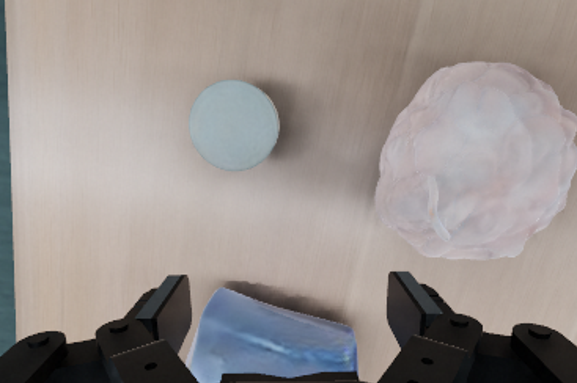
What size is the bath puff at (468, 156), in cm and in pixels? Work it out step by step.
Physical size ≈ 10.7 cm
Edge pixels: (407, 106), (550, 222)
Size in pixels = √((550 − 407)² + (222 − 106)²) = 184 px
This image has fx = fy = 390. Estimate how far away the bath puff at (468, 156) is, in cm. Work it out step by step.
Distance = focal length × physical size ÷ size in pixels = 390 × 10.7 ÷ 184 = 22.7 cm
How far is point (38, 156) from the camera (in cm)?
28.5
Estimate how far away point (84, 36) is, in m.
0.262
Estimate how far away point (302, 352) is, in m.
0.257
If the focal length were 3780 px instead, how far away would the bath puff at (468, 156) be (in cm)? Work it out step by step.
Distance = focal length × physical size ÷ size in pixels = 3780 × 10.7 ÷ 184 = 219.8 cm
